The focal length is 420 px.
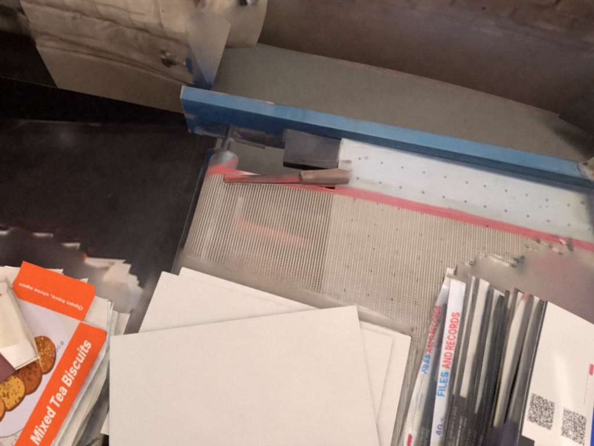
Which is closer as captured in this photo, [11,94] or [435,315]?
[435,315]

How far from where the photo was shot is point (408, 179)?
994 millimetres

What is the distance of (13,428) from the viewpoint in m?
0.830

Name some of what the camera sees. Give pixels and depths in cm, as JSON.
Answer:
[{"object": "flat sheet", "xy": [168, 308], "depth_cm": 83.7}]

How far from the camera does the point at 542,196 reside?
39.48 inches

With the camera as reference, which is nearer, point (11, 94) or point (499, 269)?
point (499, 269)

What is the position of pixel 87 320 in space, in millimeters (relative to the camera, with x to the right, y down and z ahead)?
(-457, 213, 906)

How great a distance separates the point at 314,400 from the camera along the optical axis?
0.797 metres

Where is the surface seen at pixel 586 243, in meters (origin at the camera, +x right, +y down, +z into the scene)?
(0.675, 0.047, 0.971)

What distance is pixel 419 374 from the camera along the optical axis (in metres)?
0.847

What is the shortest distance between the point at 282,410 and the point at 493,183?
709mm

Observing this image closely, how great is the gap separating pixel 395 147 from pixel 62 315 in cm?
85.3

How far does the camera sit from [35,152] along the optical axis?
3.810 feet

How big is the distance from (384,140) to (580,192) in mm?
495

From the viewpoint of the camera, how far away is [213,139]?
121.0 centimetres

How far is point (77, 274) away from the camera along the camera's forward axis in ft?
3.489

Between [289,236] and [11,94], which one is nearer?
[289,236]

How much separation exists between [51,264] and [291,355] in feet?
2.242
